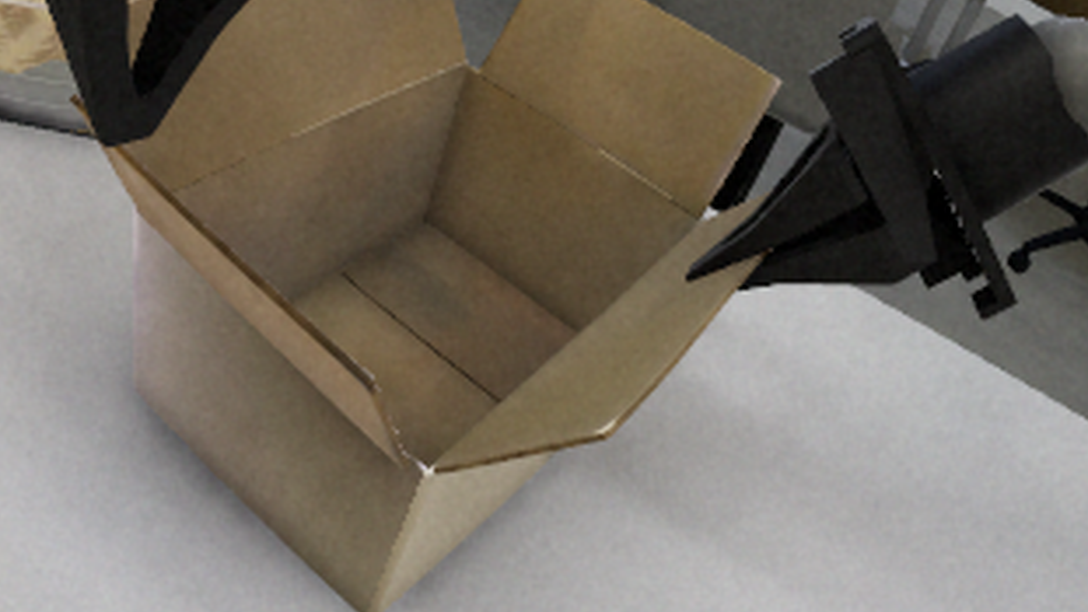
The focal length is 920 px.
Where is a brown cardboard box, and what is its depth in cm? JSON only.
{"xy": [337, 295], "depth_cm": 48.6}
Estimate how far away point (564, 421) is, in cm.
25.2
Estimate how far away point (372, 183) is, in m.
0.475
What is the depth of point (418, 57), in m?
0.454
